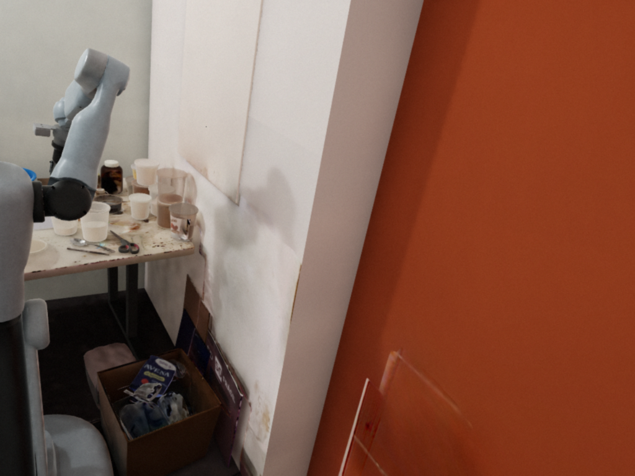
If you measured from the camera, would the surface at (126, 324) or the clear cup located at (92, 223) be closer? the clear cup located at (92, 223)
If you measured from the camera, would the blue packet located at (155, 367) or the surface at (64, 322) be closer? the blue packet located at (155, 367)
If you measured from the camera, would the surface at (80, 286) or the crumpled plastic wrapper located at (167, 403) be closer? the crumpled plastic wrapper located at (167, 403)
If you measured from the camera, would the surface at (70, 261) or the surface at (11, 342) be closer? the surface at (11, 342)
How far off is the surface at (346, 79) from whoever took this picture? 1.05 metres
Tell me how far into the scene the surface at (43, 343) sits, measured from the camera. 1.18 metres
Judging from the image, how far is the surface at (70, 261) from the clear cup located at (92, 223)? 0.17 metres
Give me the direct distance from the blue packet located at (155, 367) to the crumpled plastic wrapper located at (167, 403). 0.16 metres
